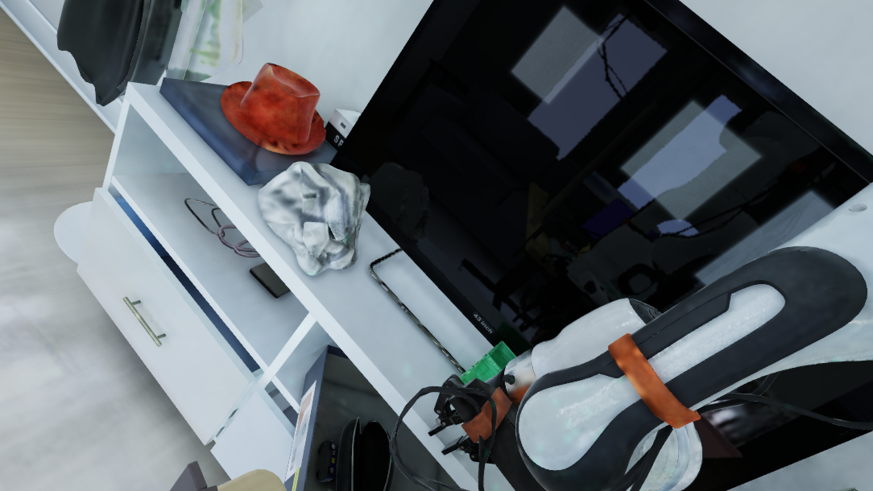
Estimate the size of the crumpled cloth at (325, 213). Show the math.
Physical span ≈ 20.8 cm
Edge pixels: (289, 166), (358, 256)
Apparent span = sqrt((358 - 289)^2 + (256 - 166)^2) = 113 px
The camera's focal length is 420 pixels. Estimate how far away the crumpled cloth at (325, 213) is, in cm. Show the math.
Distance from the camera = focal length * physical span / apparent span = 420 * 20.8 / 113 = 77.3 cm
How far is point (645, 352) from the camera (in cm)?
30.5
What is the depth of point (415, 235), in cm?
86.4
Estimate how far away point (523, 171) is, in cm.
73.6
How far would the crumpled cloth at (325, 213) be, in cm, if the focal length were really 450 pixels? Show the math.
Distance from the camera = focal length * physical span / apparent span = 450 * 20.8 / 113 = 82.8 cm
